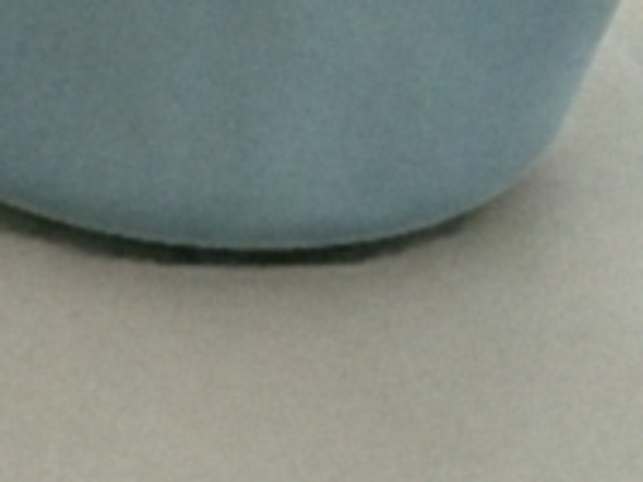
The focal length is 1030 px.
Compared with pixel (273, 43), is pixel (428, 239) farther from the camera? yep
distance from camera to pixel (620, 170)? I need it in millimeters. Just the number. 144
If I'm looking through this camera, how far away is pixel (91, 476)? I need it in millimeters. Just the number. 83
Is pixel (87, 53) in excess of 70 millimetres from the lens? yep
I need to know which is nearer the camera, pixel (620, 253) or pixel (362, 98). pixel (362, 98)
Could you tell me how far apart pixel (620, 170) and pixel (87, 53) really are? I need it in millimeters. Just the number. 82
